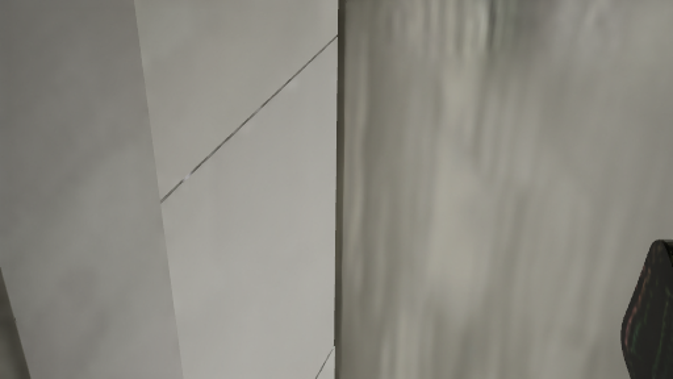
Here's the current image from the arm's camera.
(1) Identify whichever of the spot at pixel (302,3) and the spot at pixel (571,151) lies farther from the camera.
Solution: the spot at pixel (571,151)
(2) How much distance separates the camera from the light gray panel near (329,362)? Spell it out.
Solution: thirty-nine inches
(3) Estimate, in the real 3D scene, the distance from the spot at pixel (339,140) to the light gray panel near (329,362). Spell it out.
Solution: eleven inches
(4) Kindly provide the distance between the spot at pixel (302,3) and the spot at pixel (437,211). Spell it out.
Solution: fifteen inches
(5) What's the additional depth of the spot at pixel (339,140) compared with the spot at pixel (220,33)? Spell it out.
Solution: seventeen inches
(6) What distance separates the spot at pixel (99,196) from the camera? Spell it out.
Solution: six inches
